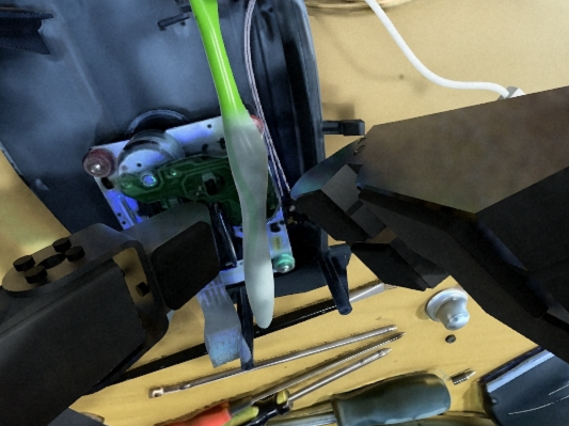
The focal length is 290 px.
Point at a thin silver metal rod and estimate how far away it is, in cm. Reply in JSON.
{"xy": [315, 349], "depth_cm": 23.3}
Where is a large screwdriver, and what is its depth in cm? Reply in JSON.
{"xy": [433, 395], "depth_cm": 26.1}
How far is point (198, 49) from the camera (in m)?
0.119
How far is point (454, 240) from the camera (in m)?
0.039
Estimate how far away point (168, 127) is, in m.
0.131
